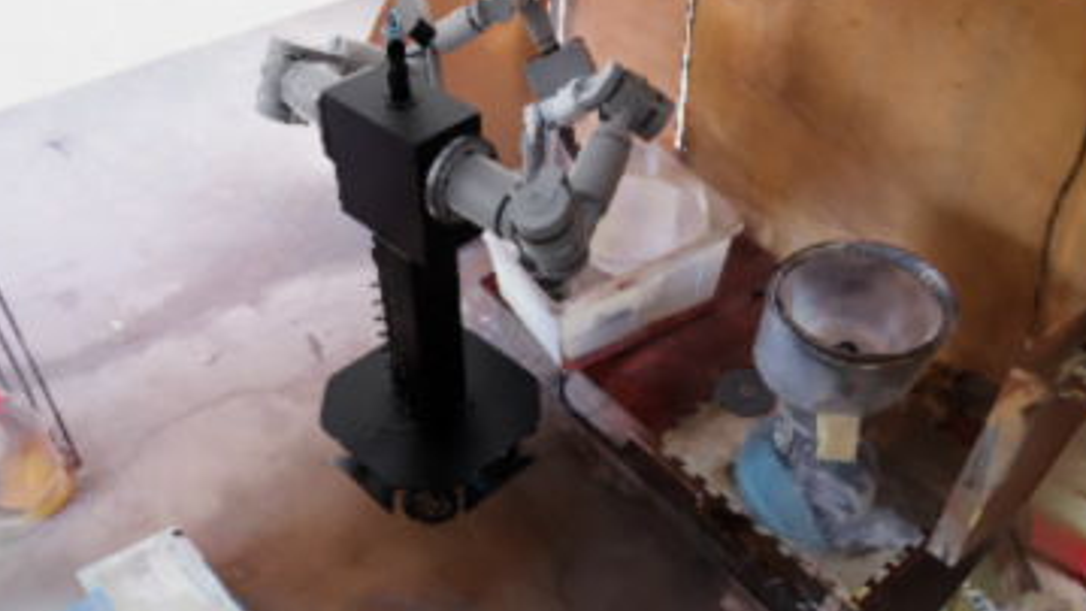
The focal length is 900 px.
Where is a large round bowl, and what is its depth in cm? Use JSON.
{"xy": [845, 310], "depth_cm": 176.1}
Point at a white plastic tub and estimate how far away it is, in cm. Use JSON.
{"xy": [633, 313], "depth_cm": 228.6}
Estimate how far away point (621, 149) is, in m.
1.691
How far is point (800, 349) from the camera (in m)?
1.586
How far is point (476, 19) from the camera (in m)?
2.061
